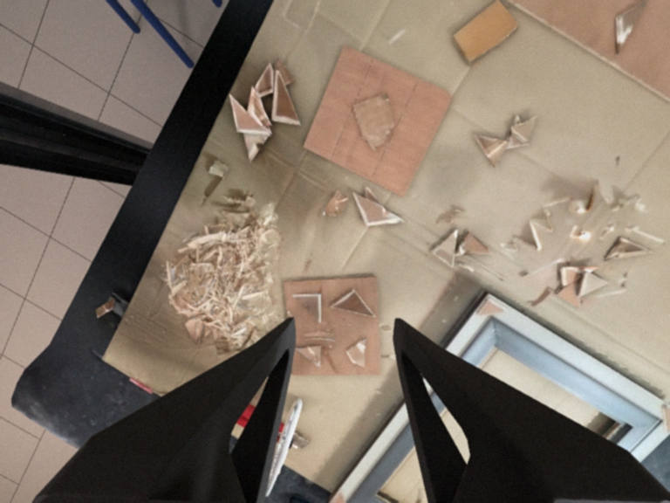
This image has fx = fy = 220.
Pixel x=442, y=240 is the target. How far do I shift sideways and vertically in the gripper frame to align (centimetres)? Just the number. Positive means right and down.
[12.7, 1.1]
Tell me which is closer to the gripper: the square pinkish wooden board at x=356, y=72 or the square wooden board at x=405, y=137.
square wooden board
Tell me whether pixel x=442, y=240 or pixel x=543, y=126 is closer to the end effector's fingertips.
pixel x=442, y=240
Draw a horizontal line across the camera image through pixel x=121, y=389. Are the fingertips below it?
no
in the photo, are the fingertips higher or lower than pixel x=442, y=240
lower
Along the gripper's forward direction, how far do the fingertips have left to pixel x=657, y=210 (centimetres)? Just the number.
17.9
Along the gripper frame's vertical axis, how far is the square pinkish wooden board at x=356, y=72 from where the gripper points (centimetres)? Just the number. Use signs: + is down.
-17.7
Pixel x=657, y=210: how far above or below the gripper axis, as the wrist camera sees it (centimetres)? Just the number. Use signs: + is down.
-2.7
